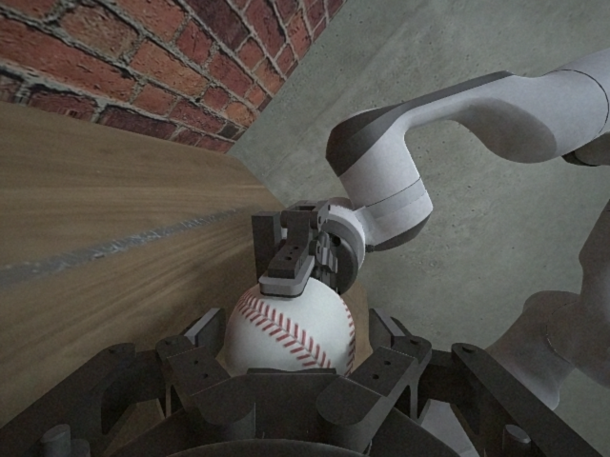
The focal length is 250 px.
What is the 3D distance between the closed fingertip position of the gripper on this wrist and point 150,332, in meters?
0.187

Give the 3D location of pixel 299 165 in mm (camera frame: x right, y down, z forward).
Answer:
(-20, -241, 938)

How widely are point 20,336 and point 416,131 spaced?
3.205ft

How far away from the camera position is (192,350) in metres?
0.086

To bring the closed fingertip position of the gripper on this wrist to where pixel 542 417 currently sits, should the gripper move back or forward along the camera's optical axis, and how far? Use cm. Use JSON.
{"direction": "back", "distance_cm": 9.0}

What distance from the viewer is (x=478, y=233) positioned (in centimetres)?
86.1

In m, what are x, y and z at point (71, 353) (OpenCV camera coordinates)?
(-0.184, 0.099, 0.195)

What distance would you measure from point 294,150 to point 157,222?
2.143 ft

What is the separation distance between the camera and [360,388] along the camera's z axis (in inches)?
2.49

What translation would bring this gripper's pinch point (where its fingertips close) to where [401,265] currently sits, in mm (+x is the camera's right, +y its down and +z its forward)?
(370, 82, 779)

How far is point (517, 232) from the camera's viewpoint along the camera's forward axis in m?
0.838

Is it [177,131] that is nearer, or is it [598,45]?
[177,131]

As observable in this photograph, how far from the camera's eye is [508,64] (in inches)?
29.93

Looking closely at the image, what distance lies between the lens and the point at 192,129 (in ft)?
2.176

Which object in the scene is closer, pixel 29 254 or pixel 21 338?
pixel 21 338

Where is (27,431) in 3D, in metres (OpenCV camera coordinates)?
(-0.067, 0.049, 0.059)

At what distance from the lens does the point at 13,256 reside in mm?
212

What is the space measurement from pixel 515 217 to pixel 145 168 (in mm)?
1073

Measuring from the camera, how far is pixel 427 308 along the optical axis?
94.3 centimetres

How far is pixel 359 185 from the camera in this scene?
1.027ft

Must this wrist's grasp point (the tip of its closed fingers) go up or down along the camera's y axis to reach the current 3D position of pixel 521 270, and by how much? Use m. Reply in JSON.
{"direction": "down", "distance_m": 0.091}

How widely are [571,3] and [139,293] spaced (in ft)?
4.152

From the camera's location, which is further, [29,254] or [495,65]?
[495,65]

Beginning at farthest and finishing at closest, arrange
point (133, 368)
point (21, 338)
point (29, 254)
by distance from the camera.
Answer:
point (29, 254), point (21, 338), point (133, 368)

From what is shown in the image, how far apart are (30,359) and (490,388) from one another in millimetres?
275

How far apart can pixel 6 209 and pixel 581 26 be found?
1.313m

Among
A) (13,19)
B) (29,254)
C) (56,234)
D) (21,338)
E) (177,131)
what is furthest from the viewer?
(177,131)
